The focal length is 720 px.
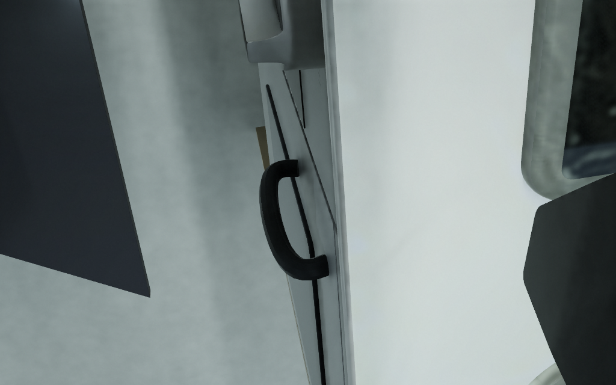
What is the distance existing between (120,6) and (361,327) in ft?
2.297

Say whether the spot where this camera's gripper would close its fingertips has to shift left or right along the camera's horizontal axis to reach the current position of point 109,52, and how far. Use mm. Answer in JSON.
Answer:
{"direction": "left", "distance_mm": 222}

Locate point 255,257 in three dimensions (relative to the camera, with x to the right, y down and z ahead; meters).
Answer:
(-0.074, 0.092, 1.018)

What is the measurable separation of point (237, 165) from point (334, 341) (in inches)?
25.38

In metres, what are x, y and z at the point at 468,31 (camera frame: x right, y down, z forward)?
(0.034, -0.034, 0.151)

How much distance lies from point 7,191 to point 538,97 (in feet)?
0.388

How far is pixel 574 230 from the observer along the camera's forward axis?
7.7cm

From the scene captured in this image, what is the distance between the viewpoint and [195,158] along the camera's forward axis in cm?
92.1

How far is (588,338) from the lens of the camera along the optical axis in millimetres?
74

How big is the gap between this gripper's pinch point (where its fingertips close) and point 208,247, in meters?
0.916

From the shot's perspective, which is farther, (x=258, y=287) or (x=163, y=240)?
(x=258, y=287)

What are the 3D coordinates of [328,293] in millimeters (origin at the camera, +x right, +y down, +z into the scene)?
(9, 42, 303)

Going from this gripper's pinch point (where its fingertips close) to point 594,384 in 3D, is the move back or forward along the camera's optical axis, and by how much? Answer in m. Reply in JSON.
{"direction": "back", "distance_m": 0.020}

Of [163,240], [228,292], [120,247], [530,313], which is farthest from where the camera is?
[228,292]

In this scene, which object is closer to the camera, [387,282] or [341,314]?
[387,282]

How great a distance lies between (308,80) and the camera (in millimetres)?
264

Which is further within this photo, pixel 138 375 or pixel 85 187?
pixel 138 375

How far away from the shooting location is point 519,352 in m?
0.205

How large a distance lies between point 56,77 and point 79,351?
0.989m

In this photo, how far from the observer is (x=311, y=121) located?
27.2cm

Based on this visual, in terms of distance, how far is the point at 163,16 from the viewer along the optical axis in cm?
82.1

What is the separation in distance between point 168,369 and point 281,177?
2.692 feet

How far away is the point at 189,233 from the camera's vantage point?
98.0 cm

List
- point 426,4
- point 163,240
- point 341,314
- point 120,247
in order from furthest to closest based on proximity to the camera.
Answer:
point 163,240
point 341,314
point 120,247
point 426,4

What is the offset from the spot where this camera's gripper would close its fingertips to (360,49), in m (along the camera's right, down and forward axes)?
(0.020, -0.036, 0.057)

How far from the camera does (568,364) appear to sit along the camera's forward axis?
7.9 cm

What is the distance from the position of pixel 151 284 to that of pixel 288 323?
21.8 centimetres
